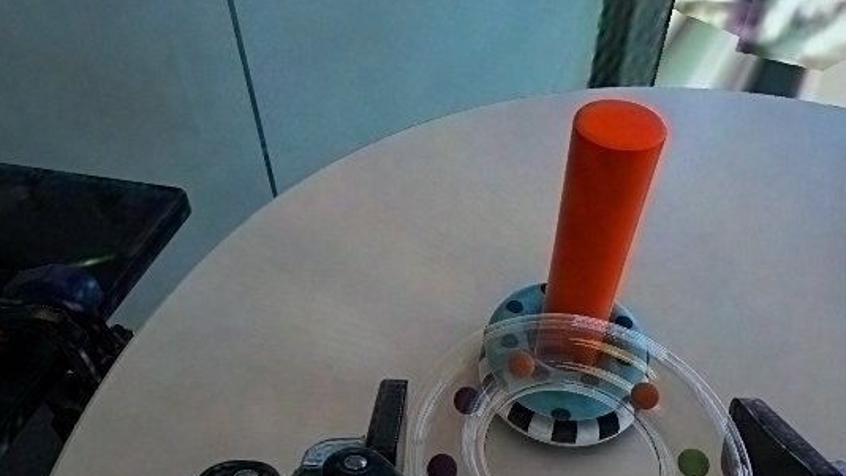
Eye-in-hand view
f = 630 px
How much more must the gripper move forward for its fingers to be level with the orange upright post located at 587,236? No need to be exact.
Approximately 13 cm.
Q: lateral offset of the orange upright post located at 587,236 from the end effector's fingertips. No need to be exact.
4 cm right.
